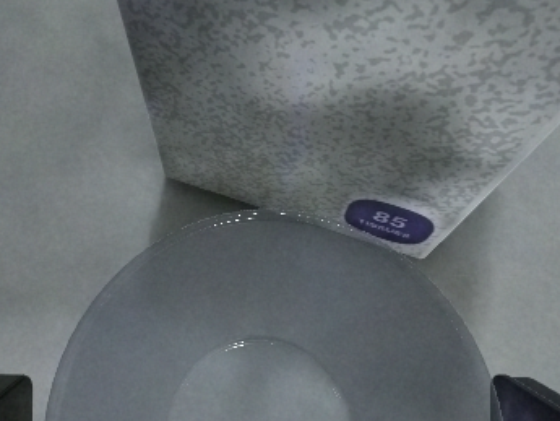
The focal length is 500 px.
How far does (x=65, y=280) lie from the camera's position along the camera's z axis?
0.619 ft

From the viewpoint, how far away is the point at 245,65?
0.432ft

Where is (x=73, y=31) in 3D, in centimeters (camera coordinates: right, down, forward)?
(-10.3, -8.9, 24.2)

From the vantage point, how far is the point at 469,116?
0.124m

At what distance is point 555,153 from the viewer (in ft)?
0.751

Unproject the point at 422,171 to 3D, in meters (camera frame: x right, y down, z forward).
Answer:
(0.041, -0.011, 0.149)

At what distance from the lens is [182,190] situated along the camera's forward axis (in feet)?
0.684

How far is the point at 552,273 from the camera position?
20.4 centimetres

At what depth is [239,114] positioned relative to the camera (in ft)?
0.499

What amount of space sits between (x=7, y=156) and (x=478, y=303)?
0.202m

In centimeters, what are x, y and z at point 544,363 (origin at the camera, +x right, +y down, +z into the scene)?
(9.5, 5.5, 18.9)

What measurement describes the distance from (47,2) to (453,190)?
220 millimetres

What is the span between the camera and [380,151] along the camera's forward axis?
5.79 inches

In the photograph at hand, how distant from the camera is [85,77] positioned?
0.230m

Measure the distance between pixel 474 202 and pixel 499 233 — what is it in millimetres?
64

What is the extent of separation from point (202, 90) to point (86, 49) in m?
0.123
